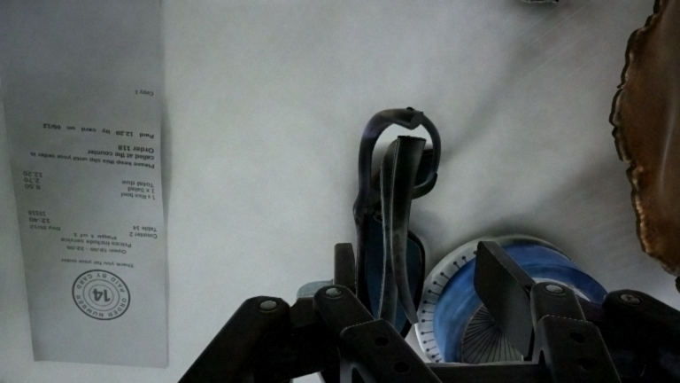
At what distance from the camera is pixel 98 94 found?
21.0 centimetres

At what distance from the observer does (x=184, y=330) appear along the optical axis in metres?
0.250

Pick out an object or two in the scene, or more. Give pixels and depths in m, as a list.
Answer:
- paper receipt (111, 161): 0.218 m

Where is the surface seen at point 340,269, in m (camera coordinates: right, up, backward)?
(0.000, -0.026, -0.139)

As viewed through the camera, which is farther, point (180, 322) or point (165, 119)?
point (180, 322)

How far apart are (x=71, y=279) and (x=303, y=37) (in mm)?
190

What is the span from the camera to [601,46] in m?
0.211

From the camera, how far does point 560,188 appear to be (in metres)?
0.231

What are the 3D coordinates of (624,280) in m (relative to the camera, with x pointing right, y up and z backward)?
(0.171, -0.054, -0.249)

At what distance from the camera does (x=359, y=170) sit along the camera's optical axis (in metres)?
0.203

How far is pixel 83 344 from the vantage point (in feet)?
0.821

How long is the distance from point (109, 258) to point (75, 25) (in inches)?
4.87

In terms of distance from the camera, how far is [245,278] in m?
0.242

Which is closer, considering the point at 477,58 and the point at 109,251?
the point at 477,58

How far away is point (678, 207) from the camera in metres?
0.191

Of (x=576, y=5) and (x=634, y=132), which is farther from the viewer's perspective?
(x=576, y=5)

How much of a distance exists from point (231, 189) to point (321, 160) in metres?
0.052

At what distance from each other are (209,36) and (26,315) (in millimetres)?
197
